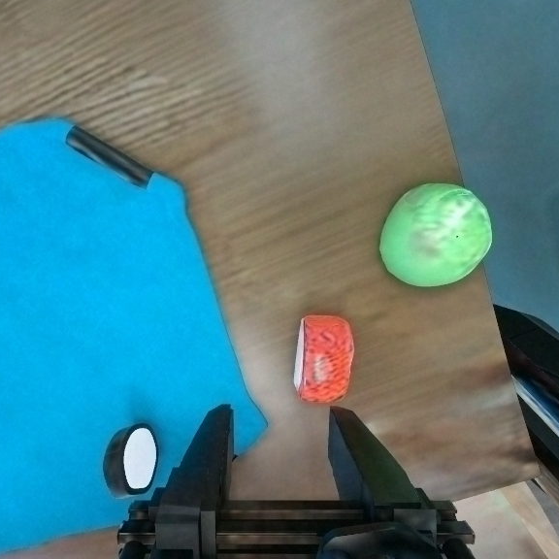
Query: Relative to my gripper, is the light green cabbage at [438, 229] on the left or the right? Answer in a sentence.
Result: From the hand's current position, the light green cabbage at [438, 229] is to the right.
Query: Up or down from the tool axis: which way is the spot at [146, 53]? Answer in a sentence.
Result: For pointing at the spot at [146, 53], the required vertical shift in the gripper's frame is up.
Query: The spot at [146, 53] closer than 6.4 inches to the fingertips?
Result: No
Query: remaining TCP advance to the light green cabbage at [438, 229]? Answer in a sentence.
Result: Measured along the approach axis, the fingertips are short of the light green cabbage at [438, 229] by 1.4 inches.
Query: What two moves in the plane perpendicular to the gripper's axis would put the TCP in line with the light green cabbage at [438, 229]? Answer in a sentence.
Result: The alignment correction needed for the light green cabbage at [438, 229] in the gripper's own frame is 3.5 inches to the right and 3.6 inches up.
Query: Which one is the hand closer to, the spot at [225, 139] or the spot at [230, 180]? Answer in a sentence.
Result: Given the spot at [225, 139] and the spot at [230, 180], the closer one to the gripper is the spot at [230, 180].
